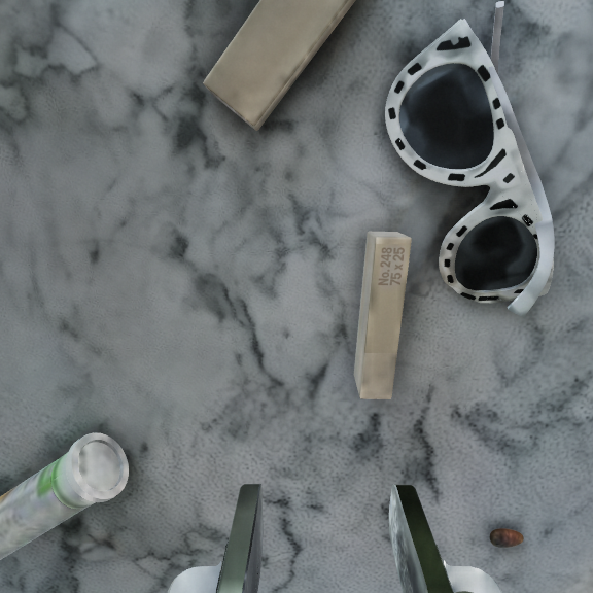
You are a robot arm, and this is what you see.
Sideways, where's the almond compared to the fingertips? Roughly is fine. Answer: right by 11 cm
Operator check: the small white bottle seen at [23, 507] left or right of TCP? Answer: left
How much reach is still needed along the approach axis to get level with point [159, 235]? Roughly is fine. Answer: 8 cm
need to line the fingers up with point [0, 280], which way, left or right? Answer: left
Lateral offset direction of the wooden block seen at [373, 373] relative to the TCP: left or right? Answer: right
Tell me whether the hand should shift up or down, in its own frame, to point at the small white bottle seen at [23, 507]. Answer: down
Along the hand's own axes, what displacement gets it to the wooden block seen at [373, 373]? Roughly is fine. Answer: right by 2 cm, up by 2 cm and forward by 5 cm
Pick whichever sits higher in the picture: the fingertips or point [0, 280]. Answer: point [0, 280]
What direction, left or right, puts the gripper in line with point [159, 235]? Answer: left
